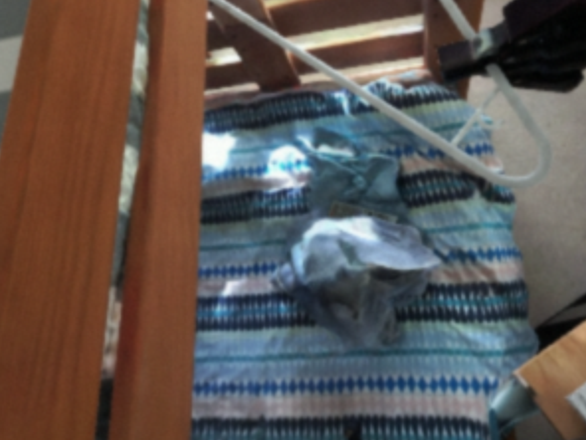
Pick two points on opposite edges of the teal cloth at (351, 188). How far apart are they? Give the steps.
Real size ~ 25.7 cm
Edge pixels: (306, 186), (395, 190)
Size in the image = sqrt((395 - 306)**2 + (190 - 186)**2) = 89 px
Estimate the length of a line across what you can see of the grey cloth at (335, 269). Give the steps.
Real size ~ 29.8 cm
Edge pixels: (291, 246), (391, 299)
Size in the image = sqrt((391 - 291)**2 + (299 - 246)**2) = 113 px
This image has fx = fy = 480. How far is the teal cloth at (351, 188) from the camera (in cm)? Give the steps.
Depth = focal length * real size / size in the image = 480 * 25.7 / 89 = 138.6 cm
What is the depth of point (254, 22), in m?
0.43
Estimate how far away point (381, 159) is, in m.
1.35
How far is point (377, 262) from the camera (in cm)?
108.4
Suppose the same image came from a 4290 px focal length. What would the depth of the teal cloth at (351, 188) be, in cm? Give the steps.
Depth = focal length * real size / size in the image = 4290 * 25.7 / 89 = 1238.8 cm
